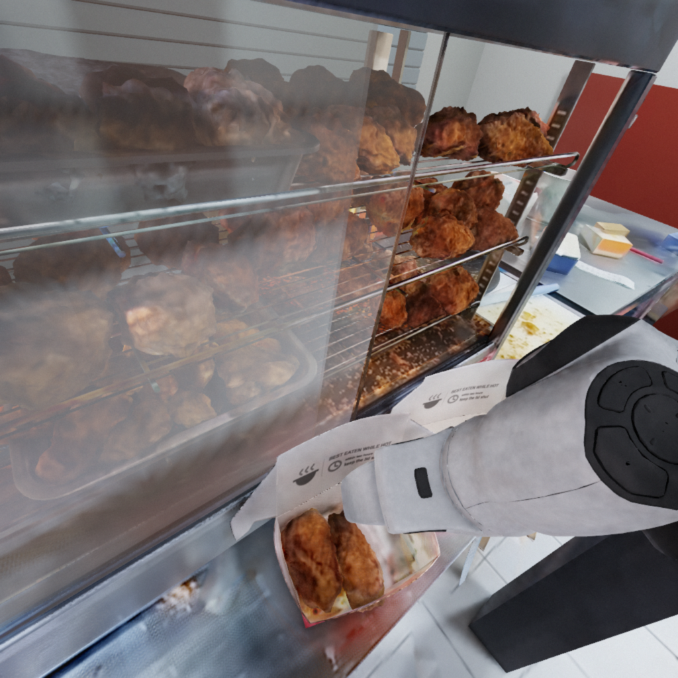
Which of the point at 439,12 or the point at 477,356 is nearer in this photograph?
the point at 439,12

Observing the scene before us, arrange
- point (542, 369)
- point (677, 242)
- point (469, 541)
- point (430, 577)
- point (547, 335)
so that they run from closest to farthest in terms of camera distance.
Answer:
1. point (542, 369)
2. point (430, 577)
3. point (469, 541)
4. point (547, 335)
5. point (677, 242)

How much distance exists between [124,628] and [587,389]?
1.683 feet

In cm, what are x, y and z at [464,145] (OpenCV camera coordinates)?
(14.1, -21.7, 40.8)

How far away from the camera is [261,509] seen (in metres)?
0.418

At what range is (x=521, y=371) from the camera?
26.3cm

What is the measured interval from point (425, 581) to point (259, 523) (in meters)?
0.229

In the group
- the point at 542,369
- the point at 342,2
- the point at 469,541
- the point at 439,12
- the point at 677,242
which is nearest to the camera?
the point at 342,2

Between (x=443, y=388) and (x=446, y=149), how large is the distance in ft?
1.025

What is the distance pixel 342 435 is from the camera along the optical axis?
0.417 meters

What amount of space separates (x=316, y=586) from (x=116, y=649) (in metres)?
0.218

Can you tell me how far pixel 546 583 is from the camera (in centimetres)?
84.0

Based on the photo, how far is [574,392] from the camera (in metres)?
0.181

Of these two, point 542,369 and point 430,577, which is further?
point 430,577

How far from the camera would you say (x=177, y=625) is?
408 millimetres

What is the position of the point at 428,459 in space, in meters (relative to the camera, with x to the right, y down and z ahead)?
(0.070, 0.094, 0.284)

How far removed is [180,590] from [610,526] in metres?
0.459

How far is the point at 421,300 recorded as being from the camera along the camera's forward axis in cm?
59.3

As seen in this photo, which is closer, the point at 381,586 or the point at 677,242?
the point at 381,586

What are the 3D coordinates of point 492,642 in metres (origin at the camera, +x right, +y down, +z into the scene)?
(0.456, 0.902, 1.081)

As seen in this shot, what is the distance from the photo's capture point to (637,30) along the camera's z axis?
0.333 metres

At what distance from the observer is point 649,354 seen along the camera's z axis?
21.2 cm

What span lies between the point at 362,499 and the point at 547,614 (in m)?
0.905
